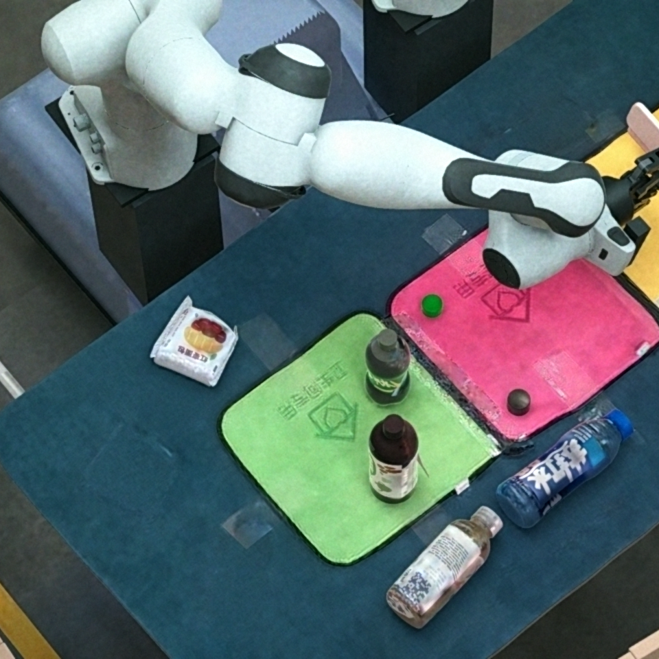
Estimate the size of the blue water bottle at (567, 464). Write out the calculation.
Physical size ≈ 19.2 cm
Edge pixels: (505, 513), (616, 427)
Size in the image = √((616 - 505)² + (513 - 427)²) = 140 px
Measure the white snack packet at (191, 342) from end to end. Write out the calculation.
Physical size ≈ 10.2 cm
Edge pixels: (166, 326), (225, 363)
Size in the image = √((225 - 166)² + (363 - 326)²) = 70 px
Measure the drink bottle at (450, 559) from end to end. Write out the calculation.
Physical size ≈ 16.8 cm
Edge pixels: (398, 615), (484, 524)
Size in the image = √((484 - 398)² + (615 - 524)²) = 125 px
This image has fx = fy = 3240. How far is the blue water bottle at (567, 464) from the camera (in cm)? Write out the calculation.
Depth = focal length · physical size / size in the image = 3240 · 19.2 / 140 = 444.3 cm
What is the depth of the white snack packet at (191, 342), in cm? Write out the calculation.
Depth = focal length · physical size / size in the image = 3240 · 10.2 / 70 = 472.1 cm
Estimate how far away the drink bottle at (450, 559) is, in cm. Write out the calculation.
Depth = focal length · physical size / size in the image = 3240 · 16.8 / 125 = 435.5 cm
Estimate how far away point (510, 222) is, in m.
4.335
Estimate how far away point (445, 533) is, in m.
4.331
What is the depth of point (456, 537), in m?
4.321
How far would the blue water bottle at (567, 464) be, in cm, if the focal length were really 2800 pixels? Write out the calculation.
Depth = focal length · physical size / size in the image = 2800 · 19.2 / 140 = 384.0 cm
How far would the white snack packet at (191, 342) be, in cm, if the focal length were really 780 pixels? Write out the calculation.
Depth = focal length · physical size / size in the image = 780 · 10.2 / 70 = 113.7 cm
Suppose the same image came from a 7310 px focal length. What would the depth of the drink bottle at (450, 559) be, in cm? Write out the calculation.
Depth = focal length · physical size / size in the image = 7310 · 16.8 / 125 = 982.5 cm
